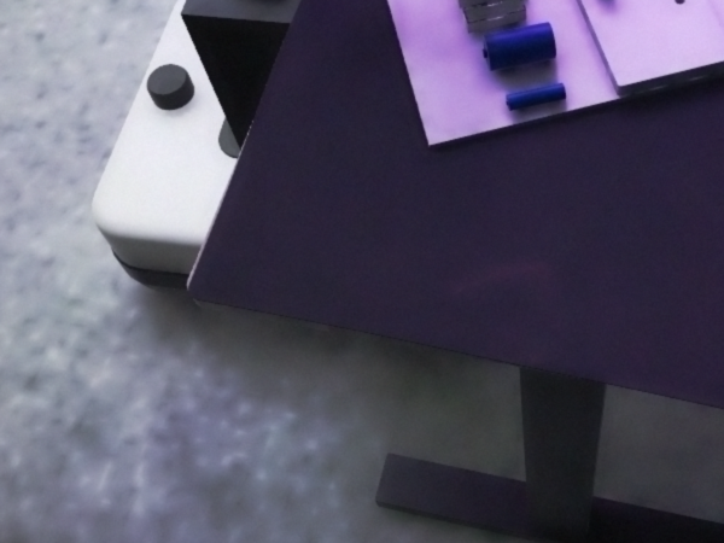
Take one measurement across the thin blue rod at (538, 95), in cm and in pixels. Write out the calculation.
True size ≈ 5.2 cm
Edge pixels: (505, 103), (565, 90)
Size in pixels = √((565 − 505)² + (103 − 90)²) = 61 px
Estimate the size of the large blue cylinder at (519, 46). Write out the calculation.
True size ≈ 6.3 cm
Edge pixels: (482, 54), (554, 39)
Size in pixels = √((554 − 482)² + (54 − 39)²) = 74 px
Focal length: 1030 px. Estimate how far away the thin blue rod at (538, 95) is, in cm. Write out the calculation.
Distance from the camera = focal length × true size / size in pixels = 1030 × 5.2 / 61 = 87.8 cm
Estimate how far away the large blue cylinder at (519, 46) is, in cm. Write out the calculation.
Distance from the camera = focal length × true size / size in pixels = 1030 × 6.3 / 74 = 87.7 cm
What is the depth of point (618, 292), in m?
0.785
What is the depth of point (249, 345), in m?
1.618
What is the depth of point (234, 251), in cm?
83.2
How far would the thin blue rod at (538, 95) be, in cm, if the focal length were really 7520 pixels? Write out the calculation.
Distance from the camera = focal length × true size / size in pixels = 7520 × 5.2 / 61 = 641.0 cm
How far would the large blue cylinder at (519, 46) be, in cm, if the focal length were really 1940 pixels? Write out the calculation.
Distance from the camera = focal length × true size / size in pixels = 1940 × 6.3 / 74 = 165.2 cm
